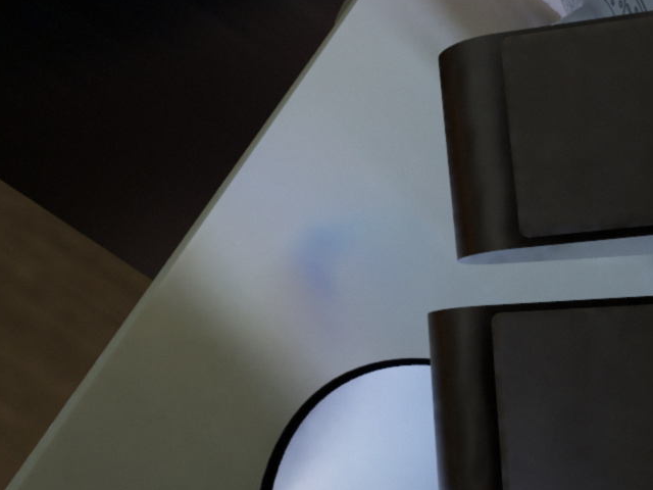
- How far away from the viewer does the spot at pixel (x=502, y=213) sit (cm)? A rough figure will do. Just the number.
= 14
- What's the depth of the spot at pixel (x=512, y=91) in this frame (cm)? A rough figure will do. Just the number.
= 14
- Estimate the depth separation of the spot at pixel (x=349, y=141) relative to the spot at pixel (x=227, y=271). [cm] A rough figure will do. Just the number.
= 9
- The spot at pixel (x=528, y=447) — depth (cm)? A rough figure will do. Just the number.
= 13
- How far is the spot at pixel (x=528, y=447) located from the spot at pixel (x=227, y=271) (cm)? A rough figure will do. Just the number.
= 16
